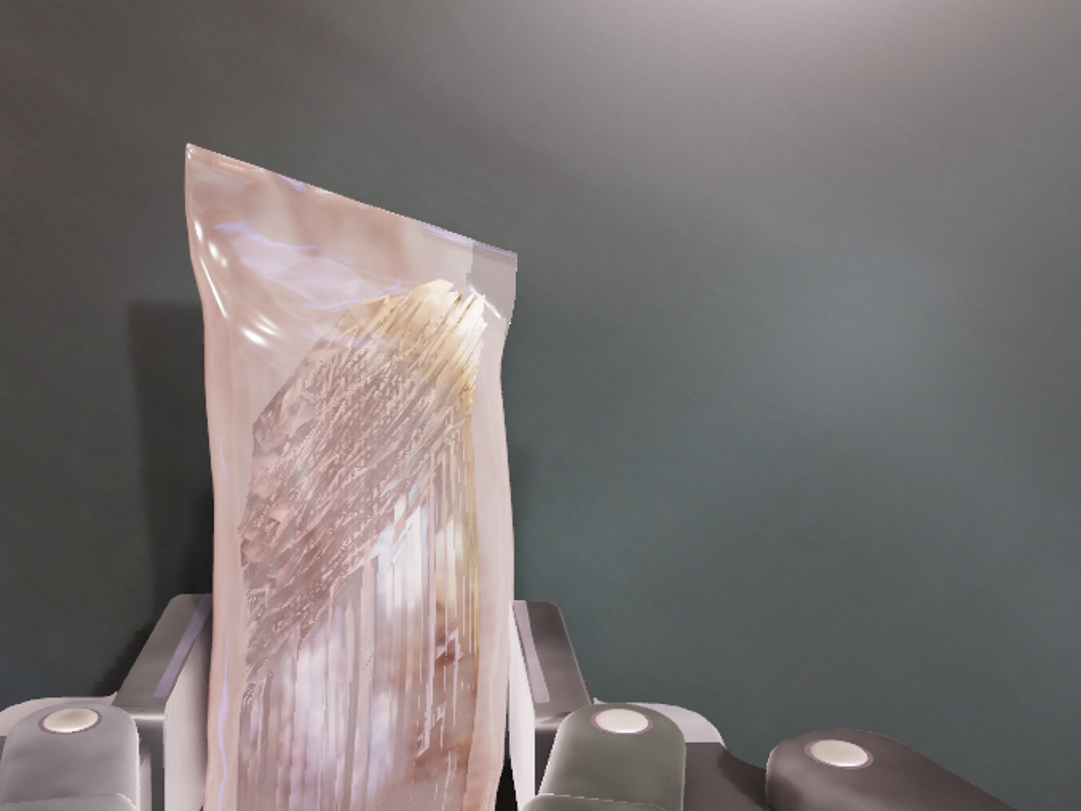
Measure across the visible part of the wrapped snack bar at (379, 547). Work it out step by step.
Real span ≈ 3.7 cm
Opposite edges: (213, 547), (513, 547)
Span in pixels = 513 - 213 = 300 px
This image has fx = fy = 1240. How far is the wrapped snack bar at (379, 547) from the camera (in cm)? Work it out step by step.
Distance from the camera = focal length × real span / span in pixels = 1240 × 3.7 / 300 = 15.3 cm
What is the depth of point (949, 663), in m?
0.189
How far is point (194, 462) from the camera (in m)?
0.181
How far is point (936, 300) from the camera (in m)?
0.179
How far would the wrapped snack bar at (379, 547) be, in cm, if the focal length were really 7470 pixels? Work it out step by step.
Distance from the camera = focal length × real span / span in pixels = 7470 × 3.7 / 300 = 92.1 cm
